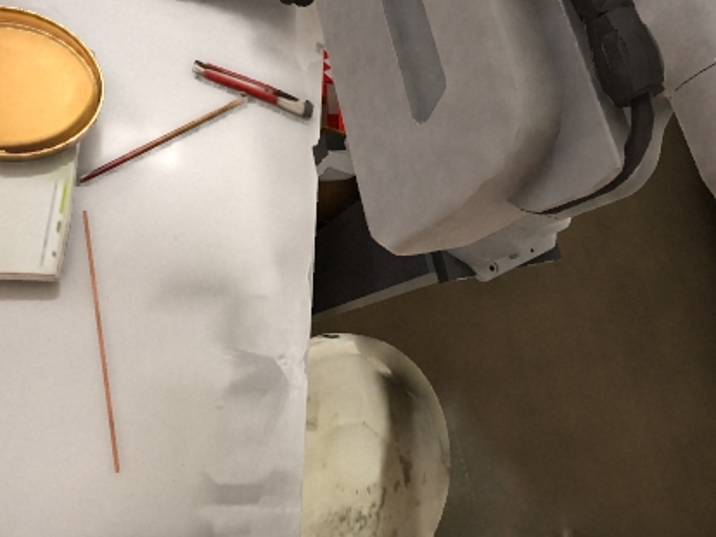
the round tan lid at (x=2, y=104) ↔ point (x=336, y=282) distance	540 millimetres.
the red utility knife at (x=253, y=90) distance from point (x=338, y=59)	414 millimetres.
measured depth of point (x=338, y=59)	158 millimetres.
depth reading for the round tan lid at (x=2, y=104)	400 millimetres.
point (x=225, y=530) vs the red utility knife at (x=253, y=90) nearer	Point (x=225, y=530).
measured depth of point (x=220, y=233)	496 millimetres.
